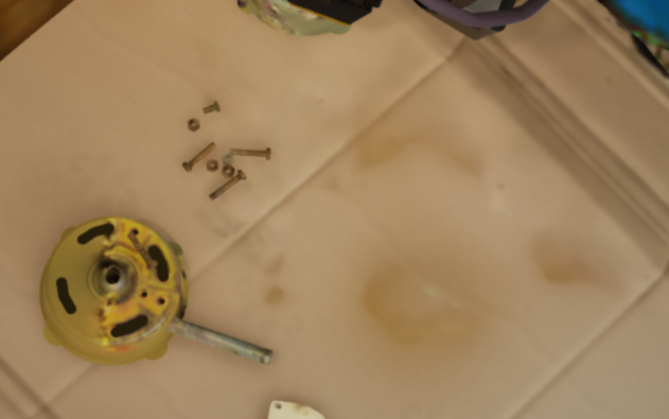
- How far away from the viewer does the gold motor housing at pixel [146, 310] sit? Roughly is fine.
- 45 inches
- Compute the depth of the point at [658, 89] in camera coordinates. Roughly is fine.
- 48 inches
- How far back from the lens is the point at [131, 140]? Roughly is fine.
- 47 inches
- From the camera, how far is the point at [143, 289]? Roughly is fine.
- 45 inches
